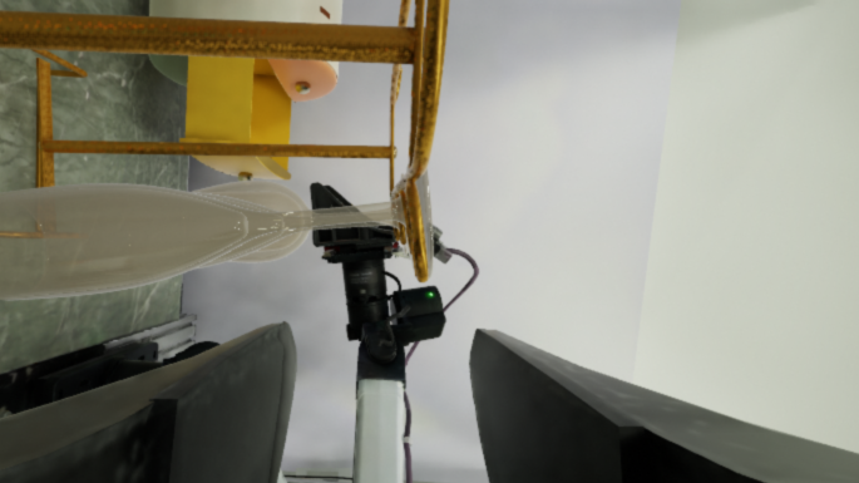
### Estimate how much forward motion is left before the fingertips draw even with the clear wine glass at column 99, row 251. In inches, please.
3.3 in

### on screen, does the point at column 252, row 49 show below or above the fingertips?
above

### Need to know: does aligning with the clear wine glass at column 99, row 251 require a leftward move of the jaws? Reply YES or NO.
YES

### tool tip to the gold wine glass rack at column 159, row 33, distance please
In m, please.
0.107 m

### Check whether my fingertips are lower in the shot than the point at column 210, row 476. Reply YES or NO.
NO

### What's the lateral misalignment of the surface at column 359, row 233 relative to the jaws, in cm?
2.9 cm left

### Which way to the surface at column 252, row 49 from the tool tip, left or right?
left

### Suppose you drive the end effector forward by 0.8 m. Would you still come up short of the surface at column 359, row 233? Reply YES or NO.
NO

